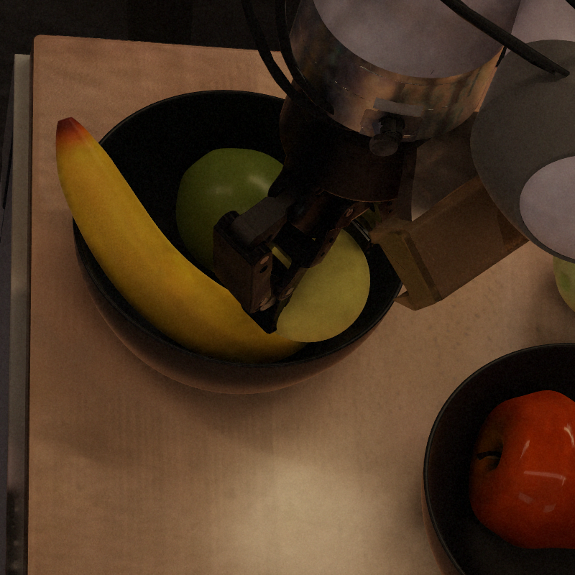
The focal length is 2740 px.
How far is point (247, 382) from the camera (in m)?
1.335
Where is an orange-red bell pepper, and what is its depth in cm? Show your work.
Pixel: (520, 450)
Endpoints: (545, 390), (545, 548)
Size in the image = 548 - 390 = 158 px
Physical size ≈ 7.6 cm
Distance from the camera = focal length · physical size / size in the image = 2740 · 7.6 / 158 = 131.8 cm
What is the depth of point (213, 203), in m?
1.379
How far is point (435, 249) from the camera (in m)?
1.142
